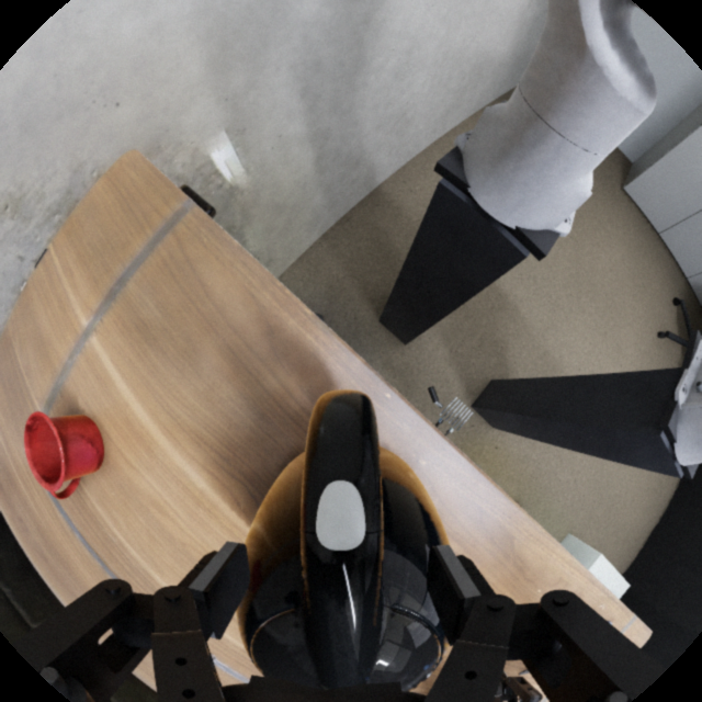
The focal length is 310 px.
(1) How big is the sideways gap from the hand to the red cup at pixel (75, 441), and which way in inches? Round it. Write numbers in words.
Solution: Left: twelve inches.
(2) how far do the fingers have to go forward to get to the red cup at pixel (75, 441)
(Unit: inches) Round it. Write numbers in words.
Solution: Six inches.
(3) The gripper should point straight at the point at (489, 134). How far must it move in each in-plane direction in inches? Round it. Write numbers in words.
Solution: Right: six inches, up: thirteen inches.
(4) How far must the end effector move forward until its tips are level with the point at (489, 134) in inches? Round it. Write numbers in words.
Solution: Four inches.
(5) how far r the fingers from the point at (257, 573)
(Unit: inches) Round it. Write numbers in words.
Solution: Two inches.
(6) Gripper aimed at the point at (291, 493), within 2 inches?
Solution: Yes.
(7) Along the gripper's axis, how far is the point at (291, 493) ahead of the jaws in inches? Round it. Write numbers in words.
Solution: Three inches.
